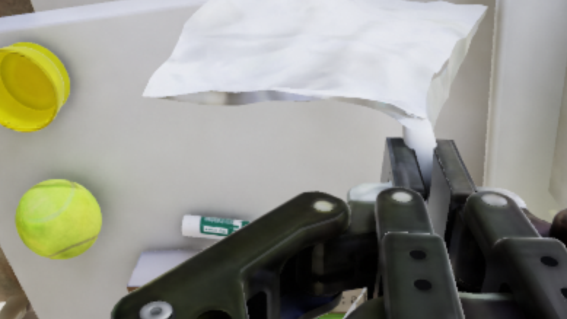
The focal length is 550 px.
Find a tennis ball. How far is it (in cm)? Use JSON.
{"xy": [67, 232], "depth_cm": 41.8}
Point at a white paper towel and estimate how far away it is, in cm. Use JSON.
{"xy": [389, 35], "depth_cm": 21.9}
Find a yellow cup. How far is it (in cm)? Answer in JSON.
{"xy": [19, 76], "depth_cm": 40.6}
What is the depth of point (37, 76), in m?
0.405
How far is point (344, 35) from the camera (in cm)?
21.8
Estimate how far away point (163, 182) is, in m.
0.456
